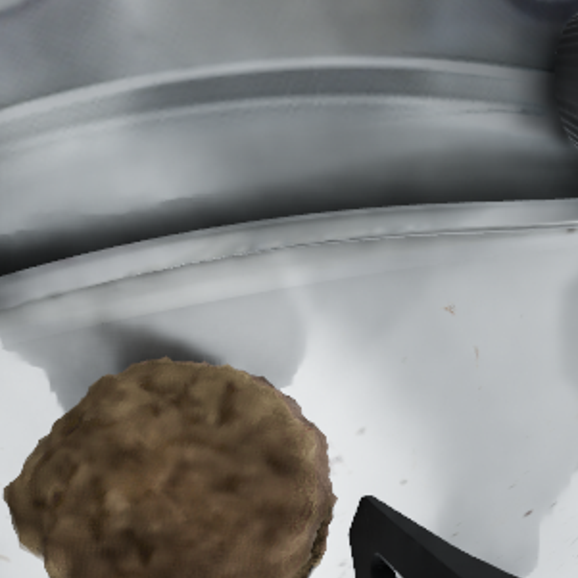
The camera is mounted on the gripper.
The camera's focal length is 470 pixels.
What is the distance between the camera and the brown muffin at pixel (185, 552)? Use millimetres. 83
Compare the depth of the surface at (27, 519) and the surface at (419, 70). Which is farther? surface at (419, 70)
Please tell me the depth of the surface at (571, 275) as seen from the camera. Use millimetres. 147
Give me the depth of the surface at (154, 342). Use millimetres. 124
